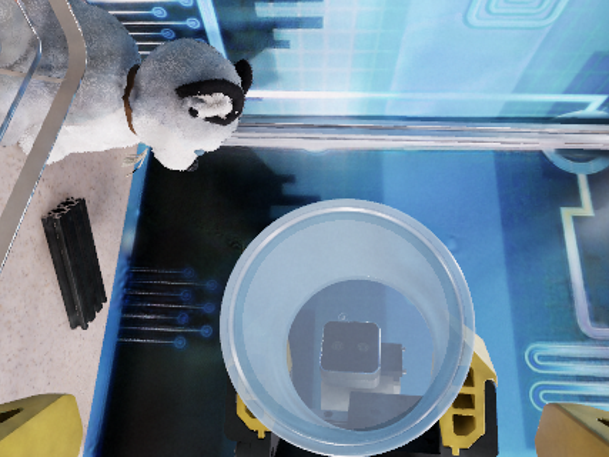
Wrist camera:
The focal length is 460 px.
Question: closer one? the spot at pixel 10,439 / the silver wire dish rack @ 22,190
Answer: The spot at pixel 10,439

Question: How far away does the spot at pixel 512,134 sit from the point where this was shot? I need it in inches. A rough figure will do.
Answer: About 30 inches

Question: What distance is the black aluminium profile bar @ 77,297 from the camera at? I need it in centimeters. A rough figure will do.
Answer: About 54 centimeters

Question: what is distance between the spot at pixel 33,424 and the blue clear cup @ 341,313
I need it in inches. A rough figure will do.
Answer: About 3 inches

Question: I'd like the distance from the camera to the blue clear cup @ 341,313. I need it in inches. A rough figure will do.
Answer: About 5 inches

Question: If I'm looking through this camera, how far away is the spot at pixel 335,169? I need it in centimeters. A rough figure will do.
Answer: About 81 centimeters

